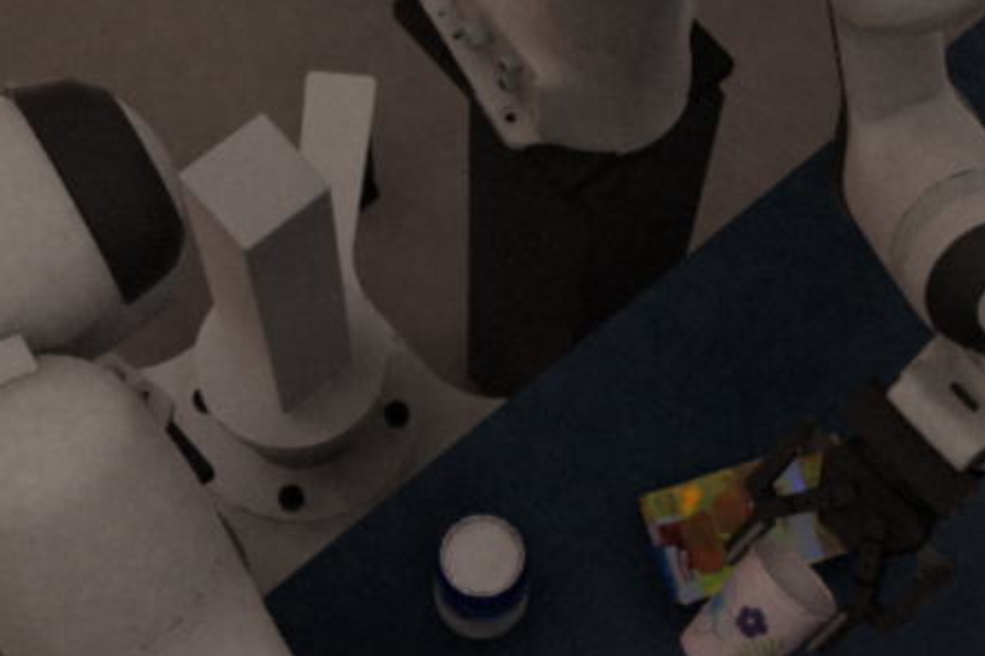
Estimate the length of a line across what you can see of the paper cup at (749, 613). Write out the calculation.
Real size ~ 6.1 cm
Endpoints: (720, 585), (789, 653)
Size in pixels = sqrt((789 - 720)**2 + (653 - 585)**2) = 97 px
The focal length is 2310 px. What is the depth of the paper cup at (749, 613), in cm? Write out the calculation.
Distance from the camera = focal length * real size / size in pixels = 2310 * 6.1 / 97 = 145.3 cm
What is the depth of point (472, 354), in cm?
236.7
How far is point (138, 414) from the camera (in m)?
0.969
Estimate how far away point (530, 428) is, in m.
1.679
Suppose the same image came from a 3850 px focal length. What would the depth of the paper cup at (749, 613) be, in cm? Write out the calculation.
Distance from the camera = focal length * real size / size in pixels = 3850 * 6.1 / 97 = 242.1 cm
